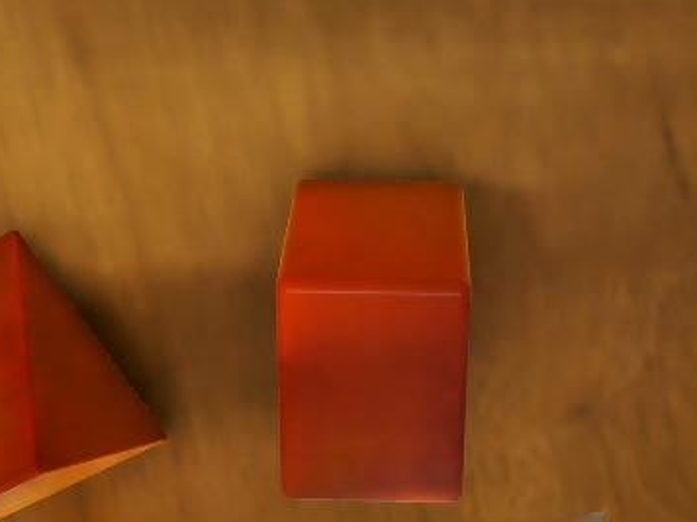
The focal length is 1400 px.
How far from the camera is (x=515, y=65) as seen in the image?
0.215m

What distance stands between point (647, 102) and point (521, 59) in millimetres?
21

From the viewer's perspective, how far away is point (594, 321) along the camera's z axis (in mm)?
234

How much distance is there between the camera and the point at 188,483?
0.252m

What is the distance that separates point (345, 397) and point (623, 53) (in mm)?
68

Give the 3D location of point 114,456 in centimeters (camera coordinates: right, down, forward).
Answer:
(-3.8, 3.2, 23.0)

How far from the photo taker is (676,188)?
8.78 inches

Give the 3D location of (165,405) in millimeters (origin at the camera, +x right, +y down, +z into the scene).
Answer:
(-32, 25, 245)

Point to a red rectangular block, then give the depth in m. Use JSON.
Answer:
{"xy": [380, 245], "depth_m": 0.200}

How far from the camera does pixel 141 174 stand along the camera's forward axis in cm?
22.6

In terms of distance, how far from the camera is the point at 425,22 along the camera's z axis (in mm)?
213

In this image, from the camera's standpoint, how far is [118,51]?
0.712 ft

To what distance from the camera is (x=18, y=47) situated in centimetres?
21.7

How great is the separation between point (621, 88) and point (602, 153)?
0.036ft
